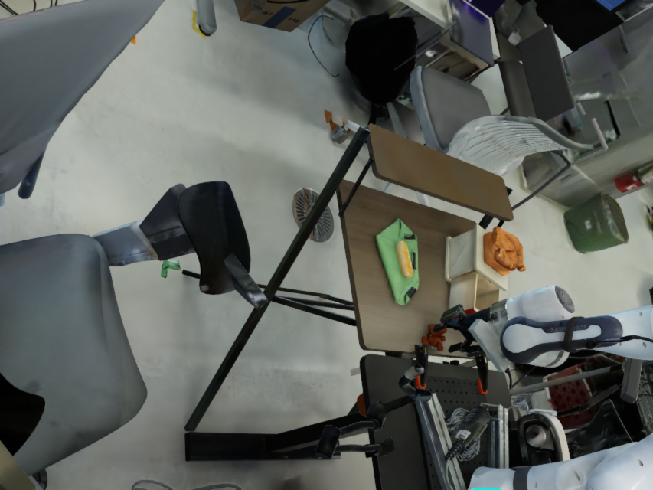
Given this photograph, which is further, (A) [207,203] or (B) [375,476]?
(B) [375,476]

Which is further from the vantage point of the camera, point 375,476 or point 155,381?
point 155,381

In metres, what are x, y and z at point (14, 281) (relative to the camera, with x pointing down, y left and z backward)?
(0.066, 0.570, -1.275)

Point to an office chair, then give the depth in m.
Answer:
(446,120), 2.828 m

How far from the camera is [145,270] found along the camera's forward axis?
84.20 inches

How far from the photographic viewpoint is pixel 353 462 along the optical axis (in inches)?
97.78

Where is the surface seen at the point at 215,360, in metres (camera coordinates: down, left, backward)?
(0.367, 0.351, -2.210)

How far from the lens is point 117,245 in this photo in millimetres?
1445

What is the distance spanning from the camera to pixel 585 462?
1.502 meters

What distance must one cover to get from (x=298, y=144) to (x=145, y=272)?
38.67 inches

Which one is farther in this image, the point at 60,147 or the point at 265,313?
the point at 265,313

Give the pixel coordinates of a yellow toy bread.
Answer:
(404, 254)

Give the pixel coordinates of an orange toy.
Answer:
(498, 250)

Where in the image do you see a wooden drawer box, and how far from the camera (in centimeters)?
(468, 246), 198.0 centimeters

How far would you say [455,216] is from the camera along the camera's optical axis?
2142 millimetres

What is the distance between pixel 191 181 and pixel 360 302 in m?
0.955

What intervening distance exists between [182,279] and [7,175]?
3.347 feet

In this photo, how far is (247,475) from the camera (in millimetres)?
2153

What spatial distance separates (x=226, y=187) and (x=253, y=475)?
3.789 ft

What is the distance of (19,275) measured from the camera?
128.5cm

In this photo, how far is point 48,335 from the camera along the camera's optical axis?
1.296 m
